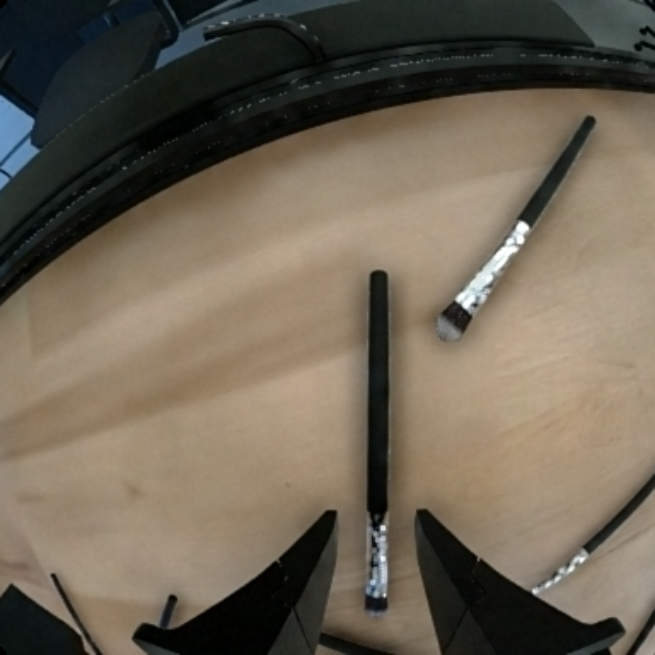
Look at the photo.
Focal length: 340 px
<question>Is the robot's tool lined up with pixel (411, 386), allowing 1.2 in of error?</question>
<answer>no</answer>
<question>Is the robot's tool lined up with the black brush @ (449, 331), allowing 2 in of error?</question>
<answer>no</answer>
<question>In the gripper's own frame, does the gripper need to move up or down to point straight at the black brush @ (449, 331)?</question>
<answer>The gripper should go up.</answer>
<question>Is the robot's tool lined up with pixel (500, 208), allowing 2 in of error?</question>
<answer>no</answer>
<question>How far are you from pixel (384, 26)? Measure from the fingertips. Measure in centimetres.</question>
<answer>Estimated at 19.2 cm.</answer>
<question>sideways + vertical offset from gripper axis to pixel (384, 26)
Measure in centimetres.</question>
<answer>Go 0.4 cm right and 18.6 cm up.</answer>
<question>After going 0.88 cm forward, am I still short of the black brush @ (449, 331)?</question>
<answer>yes</answer>
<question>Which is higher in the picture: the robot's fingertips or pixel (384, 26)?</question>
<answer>In the picture, pixel (384, 26) appears higher than the robot's fingertips.</answer>
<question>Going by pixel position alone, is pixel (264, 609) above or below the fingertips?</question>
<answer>In the picture, pixel (264, 609) is below the fingertips.</answer>
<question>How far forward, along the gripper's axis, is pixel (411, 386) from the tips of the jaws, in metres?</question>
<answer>Roughly 0.021 m.</answer>
